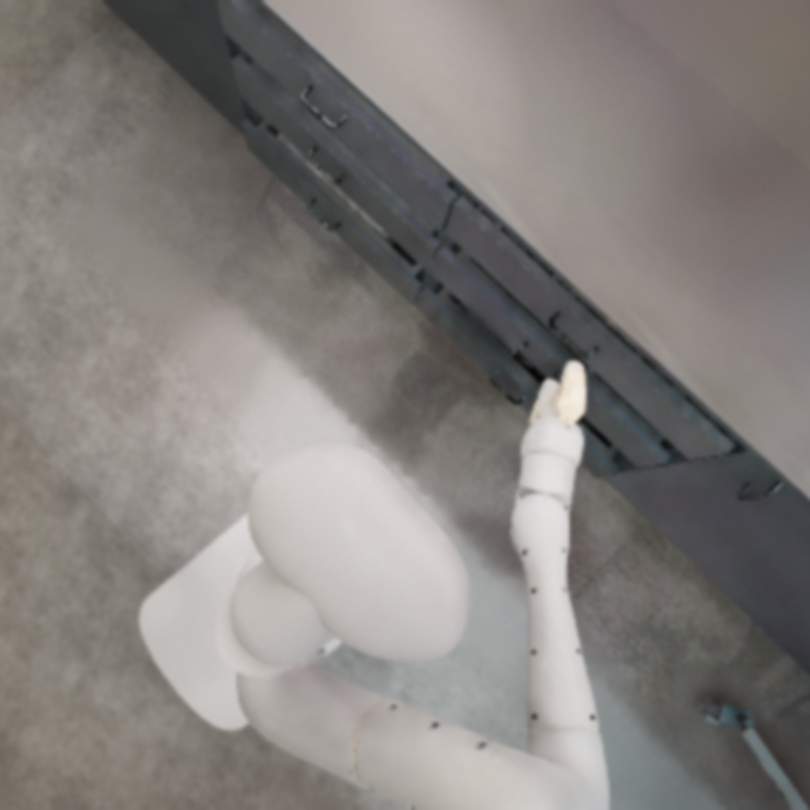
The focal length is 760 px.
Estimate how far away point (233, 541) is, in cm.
167.1
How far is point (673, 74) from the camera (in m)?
1.158
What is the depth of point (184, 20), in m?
1.655
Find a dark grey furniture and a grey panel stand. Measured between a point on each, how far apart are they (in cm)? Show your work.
Dark grey furniture: pixel (389, 268), depth: about 180.3 cm
Grey panel stand: pixel (737, 718), depth: about 173.6 cm
Gap in the image plane: about 129.9 cm
Depth gap = 180.3 - 173.6 = 6.7 cm
Distance = sqrt(gap in the image plane^2 + depth gap^2) = sqrt(129.9^2 + 6.7^2) = 130.1 cm
